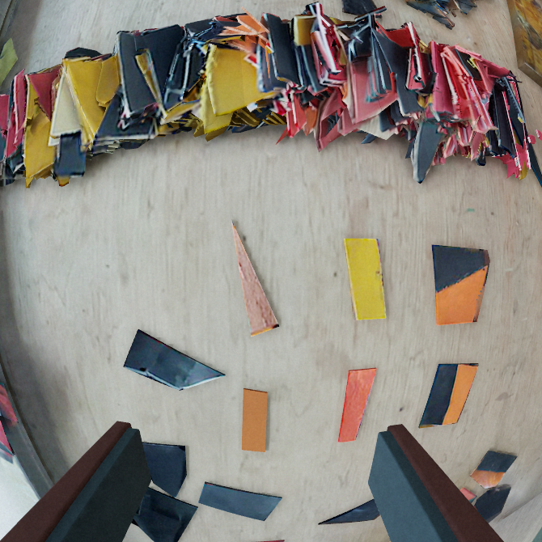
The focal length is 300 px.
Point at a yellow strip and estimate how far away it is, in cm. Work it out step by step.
Location: (367, 272)
Edge pixels: (360, 238), (370, 319)
Apparent size = sqrt((370 - 360)^2 + (319 - 238)^2) = 82 px
Real size: about 5.2 cm
Depth = focal length * real size / apparent size = 300 * 5.2 / 82 = 19.0 cm
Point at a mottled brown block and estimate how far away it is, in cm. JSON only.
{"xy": [534, 69], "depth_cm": 15.2}
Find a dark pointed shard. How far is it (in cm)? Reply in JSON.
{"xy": [370, 512], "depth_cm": 20.5}
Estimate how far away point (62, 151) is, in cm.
14.6
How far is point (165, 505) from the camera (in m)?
0.20
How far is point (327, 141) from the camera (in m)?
0.17
